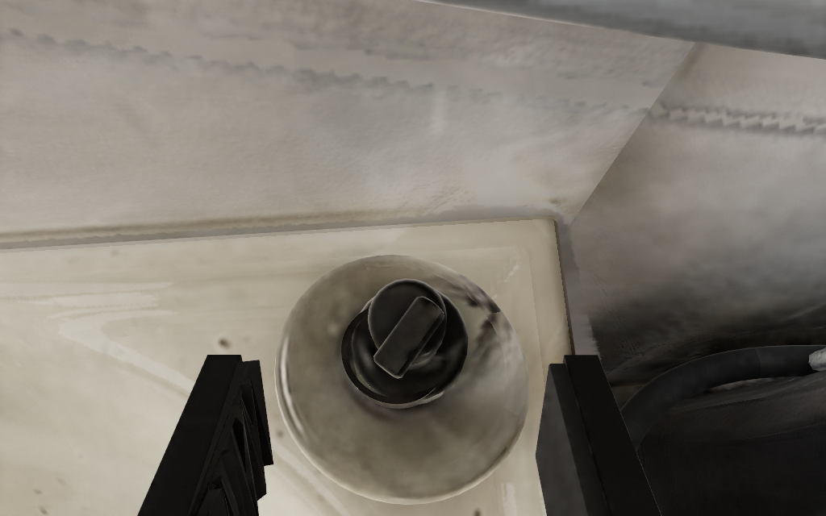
the dark grey drain hose at <647, 405> vs point <781, 479> closer to fingers: Point <781, 479>
point <481, 440> vs point <706, 502> gripper proximity: Point <481, 440>
